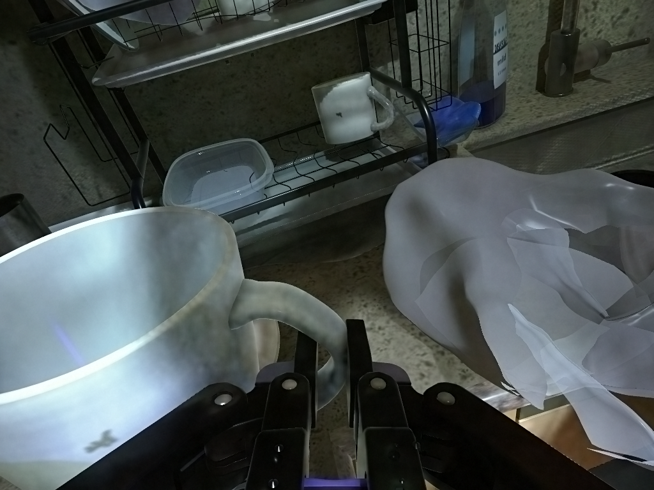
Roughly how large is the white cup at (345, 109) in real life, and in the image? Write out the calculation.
True span ≈ 11.3 cm
Endpoints: (319, 117), (386, 98)
Span in pixels = √((386 - 319)² + (117 - 98)²) = 70 px
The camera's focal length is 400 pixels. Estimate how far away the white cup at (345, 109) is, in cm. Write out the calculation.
Distance from the camera = focal length · true span / span in pixels = 400 · 11.3 / 70 = 64.6 cm
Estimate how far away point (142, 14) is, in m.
0.443
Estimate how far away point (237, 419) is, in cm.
11.0
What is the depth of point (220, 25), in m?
0.632
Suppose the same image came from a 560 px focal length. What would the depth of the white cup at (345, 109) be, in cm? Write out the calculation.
Distance from the camera = focal length · true span / span in pixels = 560 · 11.3 / 70 = 90.4 cm
